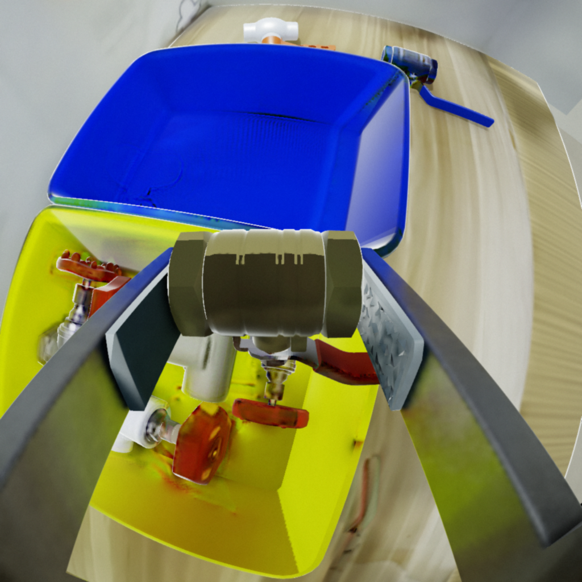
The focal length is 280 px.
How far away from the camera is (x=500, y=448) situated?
0.023m

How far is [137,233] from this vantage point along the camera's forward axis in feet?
0.502

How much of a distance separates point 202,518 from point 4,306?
202 mm

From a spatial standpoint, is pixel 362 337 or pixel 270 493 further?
pixel 270 493

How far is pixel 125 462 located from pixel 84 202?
0.605 ft

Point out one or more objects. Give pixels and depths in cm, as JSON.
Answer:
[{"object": "metal ball valve", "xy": [403, 58], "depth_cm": 23.5}, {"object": "white stop valve", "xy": [196, 450], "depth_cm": 13.6}, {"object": "brass valve", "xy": [246, 410], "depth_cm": 15.0}]

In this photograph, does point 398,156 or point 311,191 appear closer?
point 398,156

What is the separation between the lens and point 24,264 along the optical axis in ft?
0.476

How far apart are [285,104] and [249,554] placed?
0.350m

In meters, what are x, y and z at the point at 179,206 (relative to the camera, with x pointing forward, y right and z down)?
(0.229, -0.097, -0.075)

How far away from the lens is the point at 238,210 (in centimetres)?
22.6

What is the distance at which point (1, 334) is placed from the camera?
130 millimetres

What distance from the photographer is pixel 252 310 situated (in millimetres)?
68

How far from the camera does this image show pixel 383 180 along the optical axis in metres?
0.168

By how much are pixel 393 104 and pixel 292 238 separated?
0.186 metres

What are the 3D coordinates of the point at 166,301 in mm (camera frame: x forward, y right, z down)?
(68, -32, 3)

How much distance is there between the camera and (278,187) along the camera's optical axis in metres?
0.230

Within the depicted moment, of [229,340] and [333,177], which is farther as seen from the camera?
[333,177]
